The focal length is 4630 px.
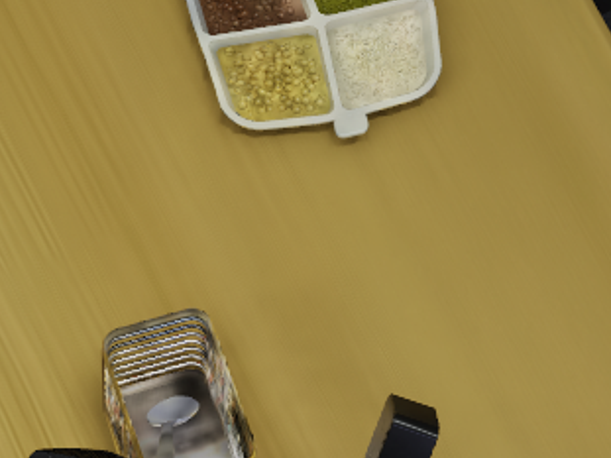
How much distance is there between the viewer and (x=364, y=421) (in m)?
3.01

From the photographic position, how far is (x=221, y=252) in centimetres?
306.5

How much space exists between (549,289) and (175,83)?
292 millimetres

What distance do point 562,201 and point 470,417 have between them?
17.4 centimetres

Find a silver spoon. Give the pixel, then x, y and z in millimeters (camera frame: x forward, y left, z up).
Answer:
(185, 405), at (2994, 78, -114)

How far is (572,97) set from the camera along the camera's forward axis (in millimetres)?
3131

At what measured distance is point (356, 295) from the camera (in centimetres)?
305.3

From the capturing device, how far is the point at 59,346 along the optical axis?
9.933 ft

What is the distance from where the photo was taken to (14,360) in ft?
9.91

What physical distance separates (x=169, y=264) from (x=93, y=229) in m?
0.06

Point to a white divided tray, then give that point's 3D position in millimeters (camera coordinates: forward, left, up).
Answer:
(321, 2), at (3141, -11, 153)

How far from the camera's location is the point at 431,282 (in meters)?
3.06

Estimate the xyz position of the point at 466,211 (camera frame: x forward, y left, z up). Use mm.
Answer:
(3086, -107, 12)

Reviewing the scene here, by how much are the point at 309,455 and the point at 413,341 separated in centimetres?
10.8

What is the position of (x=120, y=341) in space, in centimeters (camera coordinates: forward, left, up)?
(303.1, 12.1, -7.3)

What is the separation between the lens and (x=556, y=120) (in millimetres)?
3121
